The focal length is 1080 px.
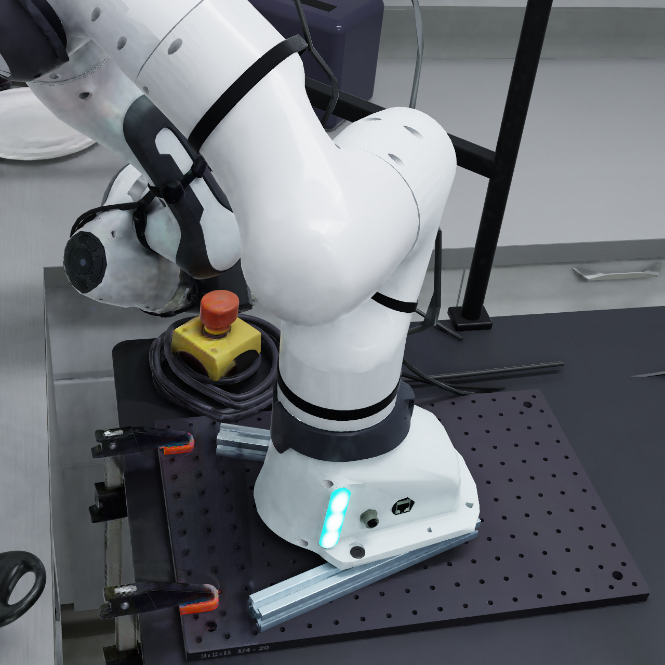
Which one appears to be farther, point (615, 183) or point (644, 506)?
point (615, 183)

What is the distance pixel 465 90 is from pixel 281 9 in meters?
0.430

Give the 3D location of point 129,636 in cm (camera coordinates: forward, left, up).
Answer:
(100.2, 18.9, -28.3)

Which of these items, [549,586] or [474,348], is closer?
[549,586]

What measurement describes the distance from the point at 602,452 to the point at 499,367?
0.174 metres

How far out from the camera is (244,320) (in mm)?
1316

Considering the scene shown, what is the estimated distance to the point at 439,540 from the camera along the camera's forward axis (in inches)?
40.95

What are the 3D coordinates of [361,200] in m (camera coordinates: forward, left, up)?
(0.793, -0.022, 0.097)

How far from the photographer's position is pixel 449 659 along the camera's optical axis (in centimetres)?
99.5

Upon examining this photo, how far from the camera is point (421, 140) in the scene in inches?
34.63

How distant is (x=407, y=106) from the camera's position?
1940 millimetres

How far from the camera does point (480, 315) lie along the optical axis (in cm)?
139.7

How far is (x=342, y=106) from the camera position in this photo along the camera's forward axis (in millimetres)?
1338

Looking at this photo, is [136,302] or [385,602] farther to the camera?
[136,302]

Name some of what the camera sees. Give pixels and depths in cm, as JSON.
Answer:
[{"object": "stop button", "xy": [199, 346], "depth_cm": 122.5}]

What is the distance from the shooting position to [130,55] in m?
0.821

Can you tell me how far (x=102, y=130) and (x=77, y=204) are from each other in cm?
53.4

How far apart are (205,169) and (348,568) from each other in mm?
448
